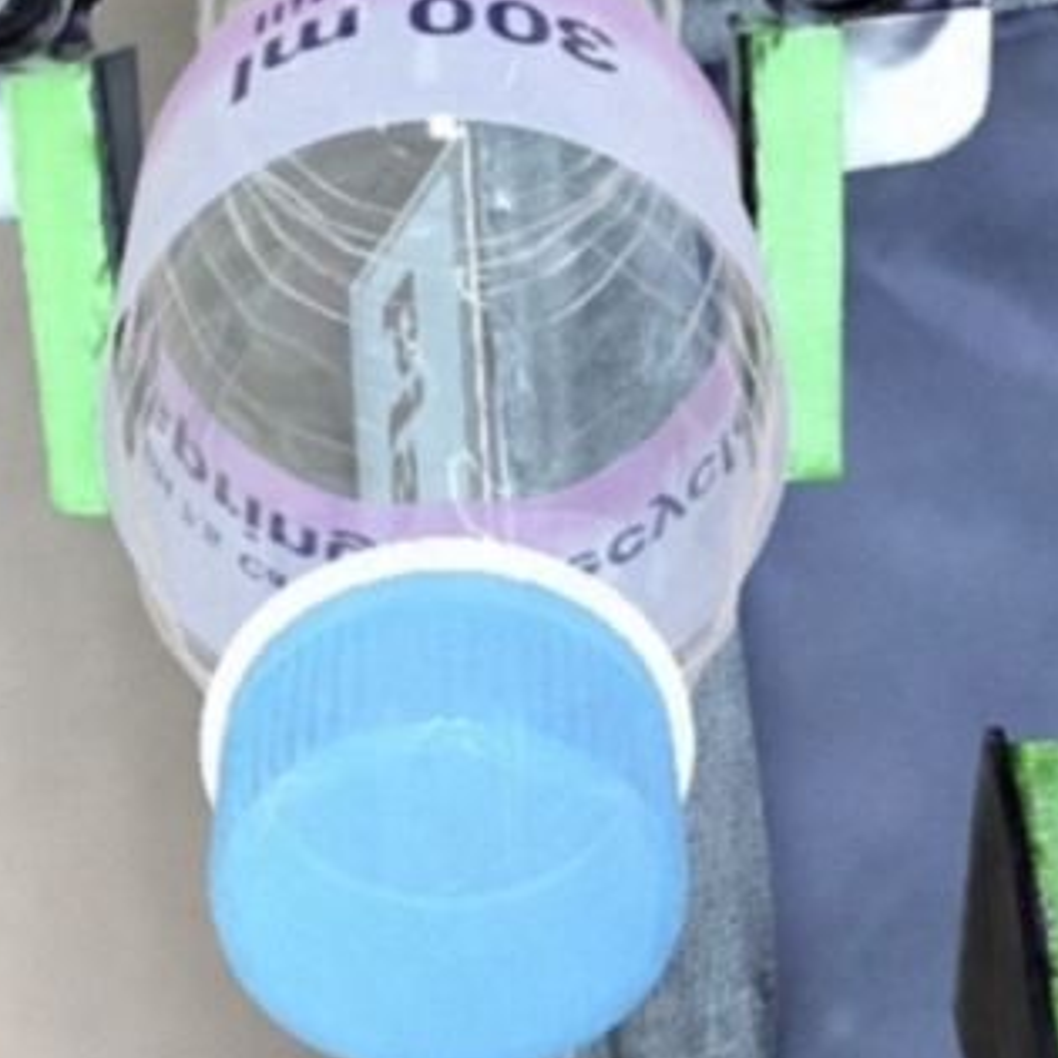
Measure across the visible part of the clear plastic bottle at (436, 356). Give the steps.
Actual size ≈ 5.2 cm
Edge pixels: (104, 356), (785, 356)
Apparent size = 785 - 104 = 681 px
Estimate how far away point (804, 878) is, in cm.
48.3
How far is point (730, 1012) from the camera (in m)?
0.472
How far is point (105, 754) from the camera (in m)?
0.496
